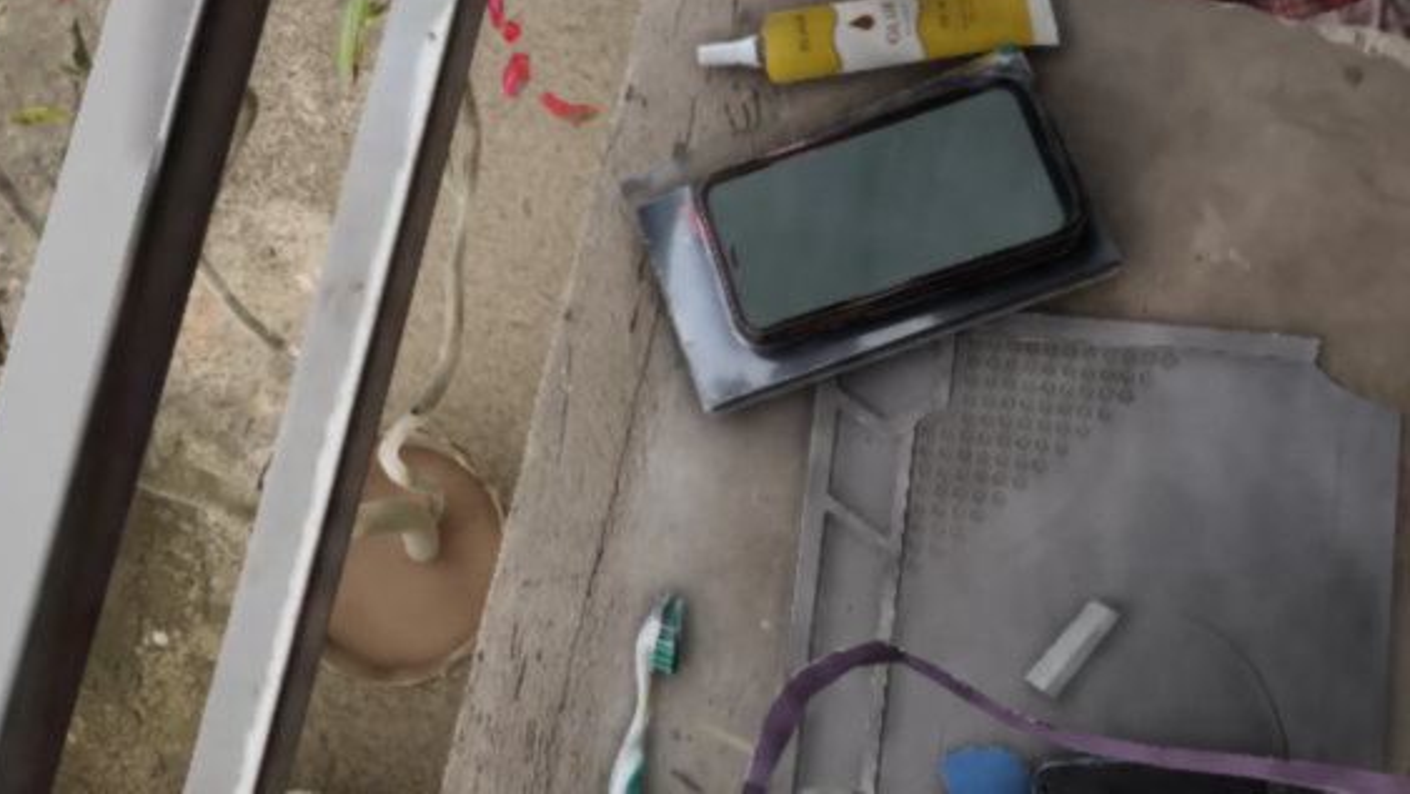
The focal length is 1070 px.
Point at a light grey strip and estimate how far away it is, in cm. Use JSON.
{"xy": [1065, 652], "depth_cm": 42.8}
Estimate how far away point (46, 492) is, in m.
0.238
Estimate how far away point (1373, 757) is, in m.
0.404
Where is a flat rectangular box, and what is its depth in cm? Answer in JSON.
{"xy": [689, 286], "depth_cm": 47.1}
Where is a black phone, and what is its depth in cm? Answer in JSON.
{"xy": [945, 164], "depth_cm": 44.5}
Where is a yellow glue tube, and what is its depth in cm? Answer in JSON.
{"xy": [952, 31], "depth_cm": 46.2}
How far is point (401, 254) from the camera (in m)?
0.377
